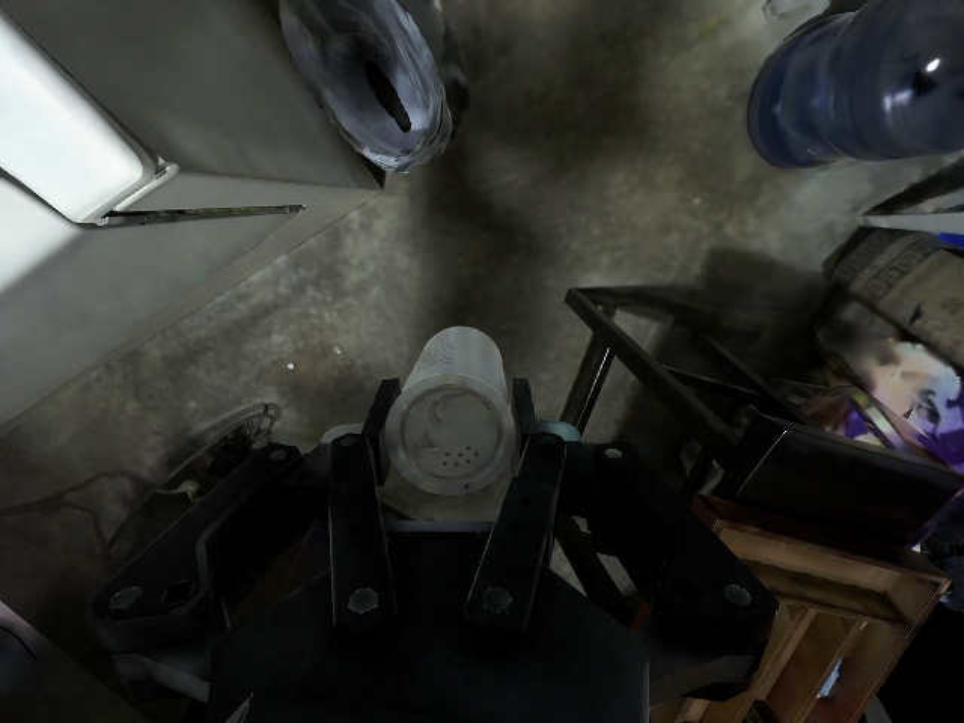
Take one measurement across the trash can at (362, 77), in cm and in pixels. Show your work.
Actual size ≈ 19.3 cm
Edge pixels: (315, 101), (427, 45)
Size in the image = √((427 − 315)² + (101 − 45)²) = 125 px
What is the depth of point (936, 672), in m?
0.92
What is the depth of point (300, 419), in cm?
120.5
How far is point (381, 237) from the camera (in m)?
1.08
